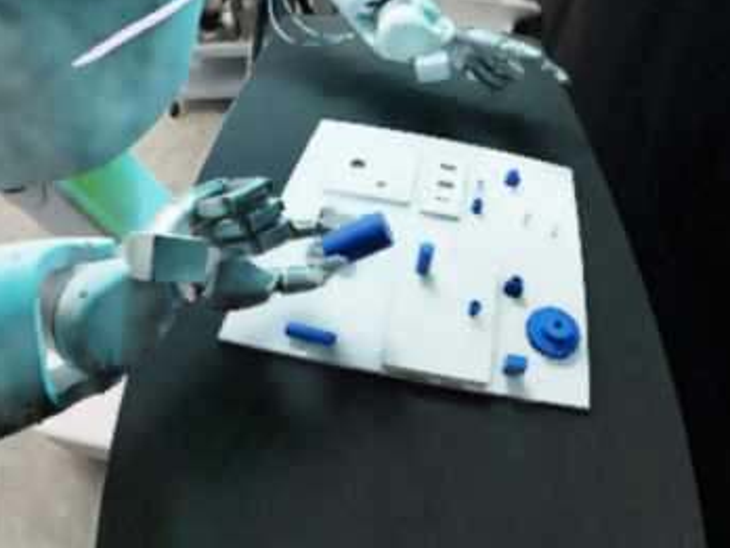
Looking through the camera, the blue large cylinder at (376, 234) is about forty centimetres away.
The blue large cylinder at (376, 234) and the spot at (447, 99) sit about forty-six centimetres from each other.
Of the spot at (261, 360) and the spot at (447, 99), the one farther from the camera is the spot at (447, 99).
